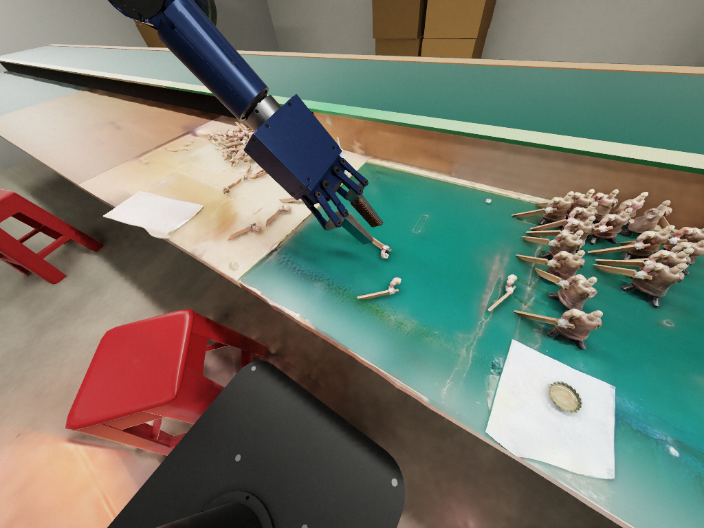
Q: Check the photo: how much farther is the stool near column 149, row 368 than the white paper sheet near column 547, row 435, in centimetres? Number only.
A: 37.0
Q: Work out whether point column 565, row 362 or point column 221, row 199 is the more distant one.
A: point column 221, row 199
Q: Let me know whether point column 350, row 78 is farther from the camera than 32 centimetres. (yes/no)
A: yes
Q: Depth of point column 598, row 335 from the viewer, in centimetres? Number only.
A: 28.4
